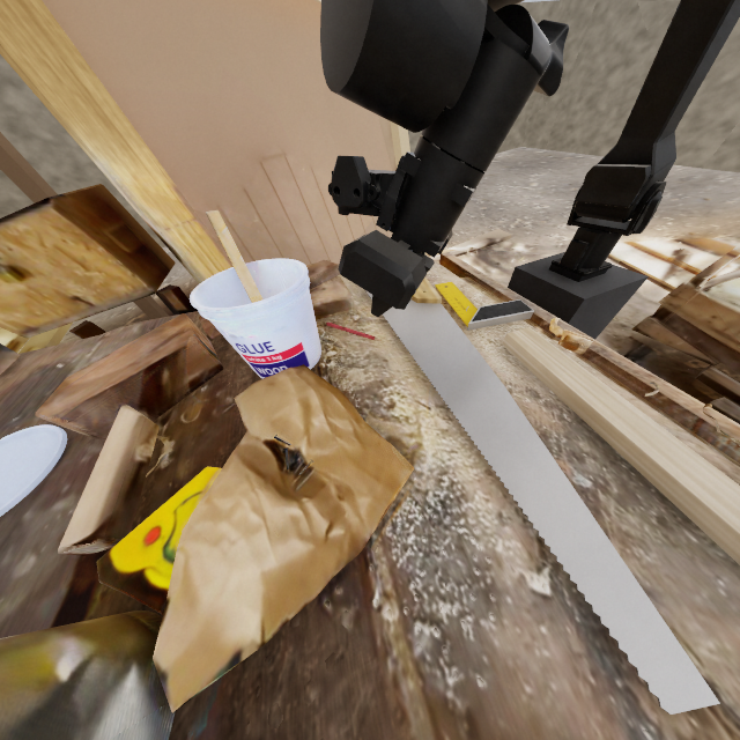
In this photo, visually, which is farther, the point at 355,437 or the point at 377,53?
the point at 355,437

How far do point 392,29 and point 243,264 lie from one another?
24.2cm

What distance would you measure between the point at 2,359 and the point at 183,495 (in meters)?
0.53

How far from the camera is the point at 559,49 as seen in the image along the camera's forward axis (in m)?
0.13

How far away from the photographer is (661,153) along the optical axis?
0.26 m

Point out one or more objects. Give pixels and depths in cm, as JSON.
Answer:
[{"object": "wooden offcut", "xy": [101, 520], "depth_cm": 16.0}, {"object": "handsaw", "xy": [629, 626], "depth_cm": 12.4}, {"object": "light wooden strip", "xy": [676, 483], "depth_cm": 16.1}, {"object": "white plastic bucket", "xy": [288, 313], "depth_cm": 22.9}, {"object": "light wooden stirring stick", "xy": [223, 230], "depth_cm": 26.0}, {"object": "brown wooden block", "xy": [156, 357], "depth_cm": 25.9}]

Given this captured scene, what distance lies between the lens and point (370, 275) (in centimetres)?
16.1

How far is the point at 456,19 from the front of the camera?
0.10m

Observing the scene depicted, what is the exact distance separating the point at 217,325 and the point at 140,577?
196mm

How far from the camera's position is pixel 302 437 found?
0.20 metres

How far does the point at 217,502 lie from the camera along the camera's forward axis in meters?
0.16

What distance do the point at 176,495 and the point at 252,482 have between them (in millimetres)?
60

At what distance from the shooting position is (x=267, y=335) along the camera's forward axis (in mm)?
231

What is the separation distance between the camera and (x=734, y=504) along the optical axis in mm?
148

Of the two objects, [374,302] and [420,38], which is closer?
[420,38]

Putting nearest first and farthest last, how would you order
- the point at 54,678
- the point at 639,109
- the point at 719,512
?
1. the point at 54,678
2. the point at 719,512
3. the point at 639,109

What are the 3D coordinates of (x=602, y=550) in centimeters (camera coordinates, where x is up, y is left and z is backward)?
(-12.0, -15.4, -14.6)

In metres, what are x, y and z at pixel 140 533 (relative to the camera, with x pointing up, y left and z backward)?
(-0.117, 0.163, -0.157)
